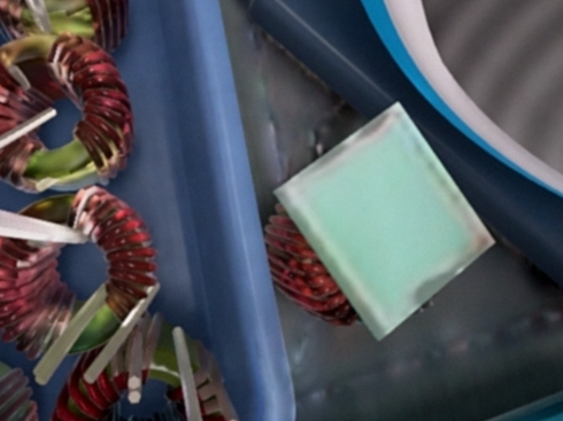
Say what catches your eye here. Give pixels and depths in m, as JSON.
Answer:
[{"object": "copper choke", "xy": [1, 85], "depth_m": 0.079}]

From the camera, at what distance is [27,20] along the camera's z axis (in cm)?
8.4

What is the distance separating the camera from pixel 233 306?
0.116 m

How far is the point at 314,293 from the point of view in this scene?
0.108 m

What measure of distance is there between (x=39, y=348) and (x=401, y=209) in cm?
9.7

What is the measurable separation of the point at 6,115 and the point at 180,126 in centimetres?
5.8

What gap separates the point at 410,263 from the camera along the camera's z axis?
0.110 metres

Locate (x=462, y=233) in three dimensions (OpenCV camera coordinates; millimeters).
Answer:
(44, 5, 116)

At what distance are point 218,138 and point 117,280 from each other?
0.162 ft

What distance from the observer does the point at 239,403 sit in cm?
11.8

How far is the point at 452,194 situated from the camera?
11.6 cm

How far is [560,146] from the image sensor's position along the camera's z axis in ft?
0.370

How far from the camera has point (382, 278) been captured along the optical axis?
0.107 metres

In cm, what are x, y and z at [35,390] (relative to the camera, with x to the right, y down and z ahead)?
(-8.1, 5.8, 10.9)
